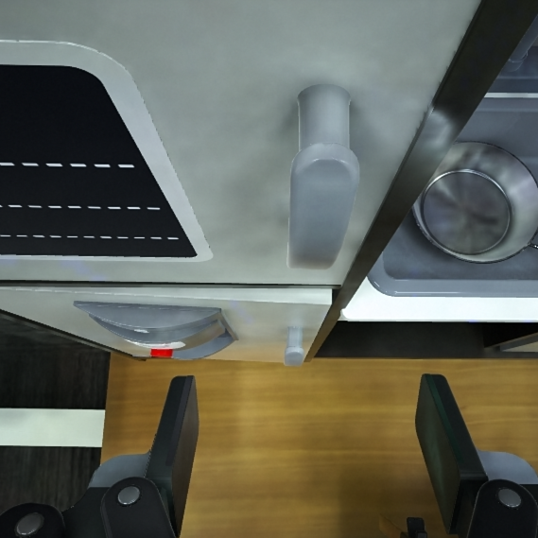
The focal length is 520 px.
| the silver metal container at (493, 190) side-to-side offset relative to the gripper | right: 20.0 centimeters |
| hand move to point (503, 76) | right: 18.2 centimeters, up: 4.8 centimeters and forward: 35.0 centimeters |
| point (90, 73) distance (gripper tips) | 10.6 centimeters |
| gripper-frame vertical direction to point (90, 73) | up |
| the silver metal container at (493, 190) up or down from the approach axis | down |
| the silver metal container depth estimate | 51.8 centimeters |
